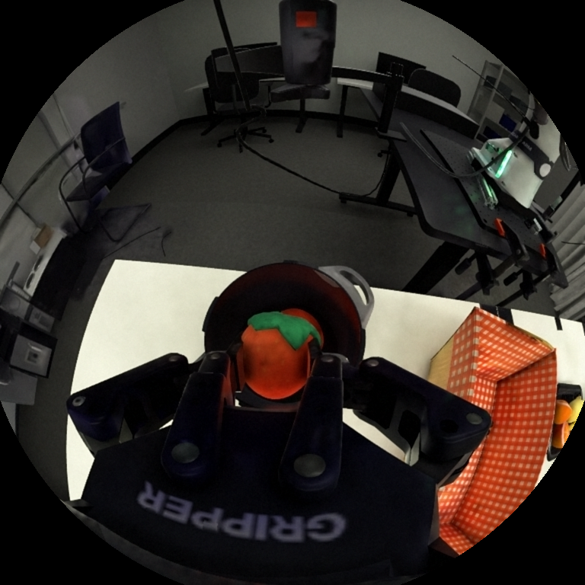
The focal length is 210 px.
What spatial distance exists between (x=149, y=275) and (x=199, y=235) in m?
1.182

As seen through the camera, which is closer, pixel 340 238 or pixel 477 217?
pixel 477 217

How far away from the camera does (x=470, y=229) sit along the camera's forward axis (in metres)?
0.271

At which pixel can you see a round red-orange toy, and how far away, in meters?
(278, 353), 0.103 meters

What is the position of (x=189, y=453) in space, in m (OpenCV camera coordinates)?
(-0.020, 0.032, 0.031)

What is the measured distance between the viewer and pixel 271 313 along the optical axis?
0.121 metres

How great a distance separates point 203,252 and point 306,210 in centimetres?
74.5

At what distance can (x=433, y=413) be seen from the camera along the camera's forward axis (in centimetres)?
4.5

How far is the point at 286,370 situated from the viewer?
0.338ft

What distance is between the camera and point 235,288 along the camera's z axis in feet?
0.561

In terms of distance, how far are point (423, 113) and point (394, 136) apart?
0.507 metres

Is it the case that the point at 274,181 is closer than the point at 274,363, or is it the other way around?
the point at 274,363

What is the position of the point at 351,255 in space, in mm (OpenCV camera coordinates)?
(354, -222, 1243)

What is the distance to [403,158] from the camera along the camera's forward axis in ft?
1.176

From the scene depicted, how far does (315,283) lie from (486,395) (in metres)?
0.285

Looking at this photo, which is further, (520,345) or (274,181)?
(274,181)

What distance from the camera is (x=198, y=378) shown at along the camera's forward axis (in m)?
0.061

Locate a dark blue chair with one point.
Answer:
(107,138)

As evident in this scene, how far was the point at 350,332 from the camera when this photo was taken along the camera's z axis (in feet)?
0.551
